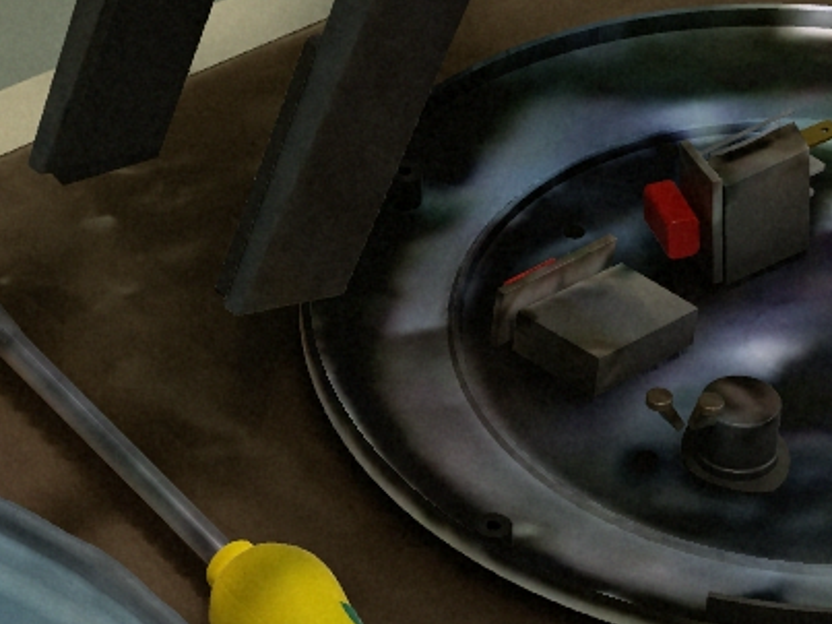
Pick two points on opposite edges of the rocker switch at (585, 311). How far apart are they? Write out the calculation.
Real size ≈ 2.7 cm
Edges: (557, 259), (623, 380)
Apparent size = √((623 - 557)² + (380 - 259)²) = 138 px
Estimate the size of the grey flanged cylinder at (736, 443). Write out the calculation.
Real size ≈ 2.2 cm
Edges: (736, 376), (736, 493)
Apparent size = 493 - 376 = 117 px
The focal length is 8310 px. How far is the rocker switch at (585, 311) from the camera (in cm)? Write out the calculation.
Depth = focal length × real size / apparent size = 8310 × 2.7 / 138 = 162.6 cm
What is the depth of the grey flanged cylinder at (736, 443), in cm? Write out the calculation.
Depth = focal length × real size / apparent size = 8310 × 2.2 / 117 = 156.3 cm
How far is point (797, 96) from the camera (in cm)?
166.1
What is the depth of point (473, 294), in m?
1.61
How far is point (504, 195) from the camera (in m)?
1.63
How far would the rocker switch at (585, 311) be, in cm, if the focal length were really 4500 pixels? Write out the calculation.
Depth = focal length × real size / apparent size = 4500 × 2.7 / 138 = 88.0 cm
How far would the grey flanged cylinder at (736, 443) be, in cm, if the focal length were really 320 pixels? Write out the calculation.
Depth = focal length × real size / apparent size = 320 × 2.2 / 117 = 6.0 cm
